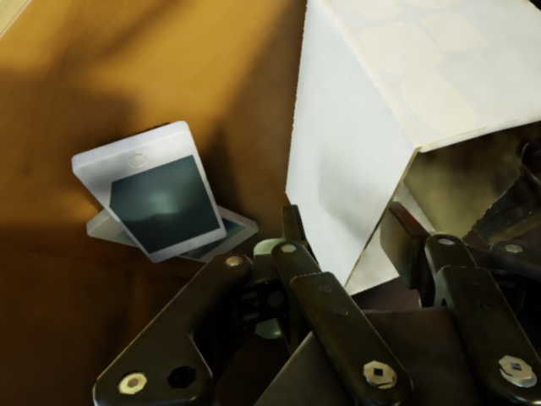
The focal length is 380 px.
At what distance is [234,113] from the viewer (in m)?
0.189

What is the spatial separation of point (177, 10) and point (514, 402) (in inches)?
5.77

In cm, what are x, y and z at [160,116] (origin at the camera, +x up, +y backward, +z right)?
(4.0, -17.3, -5.0)

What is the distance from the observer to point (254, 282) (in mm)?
116

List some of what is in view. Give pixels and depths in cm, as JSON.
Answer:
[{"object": "white phone", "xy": [135, 172], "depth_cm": 17.4}]

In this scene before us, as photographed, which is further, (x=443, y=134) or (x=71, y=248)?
(x=71, y=248)

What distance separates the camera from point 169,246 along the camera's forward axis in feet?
0.788

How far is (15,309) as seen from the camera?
0.196 m

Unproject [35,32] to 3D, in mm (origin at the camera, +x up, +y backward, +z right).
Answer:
(56, -126, -78)

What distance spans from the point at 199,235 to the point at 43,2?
15.2cm

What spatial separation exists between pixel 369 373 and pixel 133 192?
0.148m

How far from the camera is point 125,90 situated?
0.156 m

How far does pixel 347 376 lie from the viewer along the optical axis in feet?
0.233

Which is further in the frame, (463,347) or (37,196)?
(37,196)

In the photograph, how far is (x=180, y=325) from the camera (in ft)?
0.298

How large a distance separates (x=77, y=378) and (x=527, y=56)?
250 millimetres

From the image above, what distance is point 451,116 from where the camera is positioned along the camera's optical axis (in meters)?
0.116

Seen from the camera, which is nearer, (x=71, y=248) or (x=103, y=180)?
(x=103, y=180)
